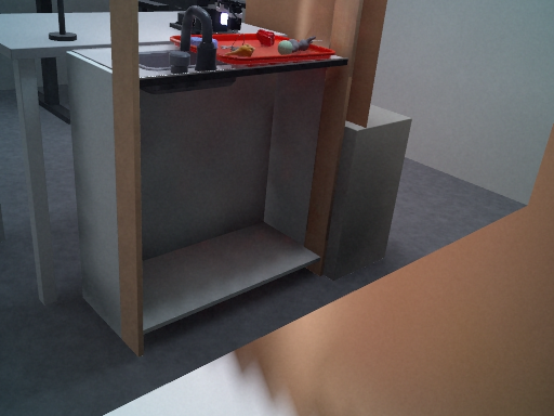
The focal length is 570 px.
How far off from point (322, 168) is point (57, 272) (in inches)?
36.28

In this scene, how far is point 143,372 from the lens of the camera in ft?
4.798

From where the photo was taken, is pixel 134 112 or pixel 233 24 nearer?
pixel 134 112

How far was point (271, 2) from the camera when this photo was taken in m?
1.905

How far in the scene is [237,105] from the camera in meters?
1.822

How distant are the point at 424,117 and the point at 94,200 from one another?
6.624 ft

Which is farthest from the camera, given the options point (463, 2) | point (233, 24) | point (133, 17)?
point (463, 2)

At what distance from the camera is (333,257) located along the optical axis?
1902mm

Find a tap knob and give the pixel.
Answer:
[176,59]

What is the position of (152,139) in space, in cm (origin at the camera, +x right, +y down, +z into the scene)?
(-36.5, -20.1, 165.1)

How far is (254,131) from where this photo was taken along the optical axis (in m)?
1.917

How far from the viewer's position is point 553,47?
7.993 feet

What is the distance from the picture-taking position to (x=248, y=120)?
73.94 inches

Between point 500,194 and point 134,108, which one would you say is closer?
point 134,108

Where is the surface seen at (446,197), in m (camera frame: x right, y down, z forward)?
(0.802, -0.049, 2.680)

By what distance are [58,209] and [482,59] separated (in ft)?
6.622

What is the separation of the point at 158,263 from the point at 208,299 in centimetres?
24.7

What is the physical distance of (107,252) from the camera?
1502 mm
